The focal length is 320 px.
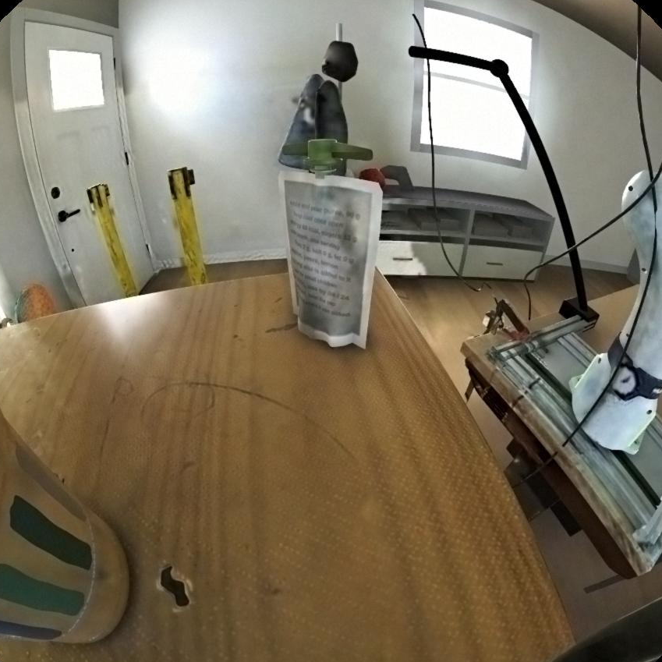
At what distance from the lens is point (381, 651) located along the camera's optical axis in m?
0.07

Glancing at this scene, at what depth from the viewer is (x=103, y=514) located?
111 millimetres

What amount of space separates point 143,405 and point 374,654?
0.18 meters

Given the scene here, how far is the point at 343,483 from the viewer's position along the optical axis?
13.6 cm

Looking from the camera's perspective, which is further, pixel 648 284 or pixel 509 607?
pixel 648 284

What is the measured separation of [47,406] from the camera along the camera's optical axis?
0.16 metres

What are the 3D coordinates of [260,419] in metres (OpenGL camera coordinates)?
(-0.039, -0.049, -0.166)

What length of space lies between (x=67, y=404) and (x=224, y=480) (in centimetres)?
14.0

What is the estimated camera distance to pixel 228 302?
0.26 m

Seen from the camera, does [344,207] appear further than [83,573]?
Yes

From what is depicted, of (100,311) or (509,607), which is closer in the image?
(509,607)

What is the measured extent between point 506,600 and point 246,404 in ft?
0.56

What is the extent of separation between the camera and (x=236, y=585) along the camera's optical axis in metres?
0.10

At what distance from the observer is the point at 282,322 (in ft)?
0.77

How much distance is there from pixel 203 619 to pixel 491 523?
13.3cm

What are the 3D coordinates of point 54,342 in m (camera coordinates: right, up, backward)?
(-0.263, -0.008, -0.219)

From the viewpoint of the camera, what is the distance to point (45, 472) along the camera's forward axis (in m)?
0.07
